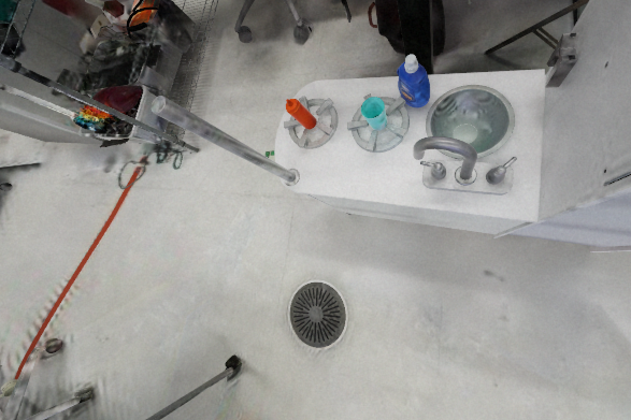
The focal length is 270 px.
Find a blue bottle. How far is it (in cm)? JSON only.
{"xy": [411, 83], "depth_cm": 52.4}
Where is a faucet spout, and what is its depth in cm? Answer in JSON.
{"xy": [453, 144], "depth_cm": 39.7}
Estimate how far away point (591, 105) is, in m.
0.336
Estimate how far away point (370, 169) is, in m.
0.607
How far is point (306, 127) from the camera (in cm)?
65.7
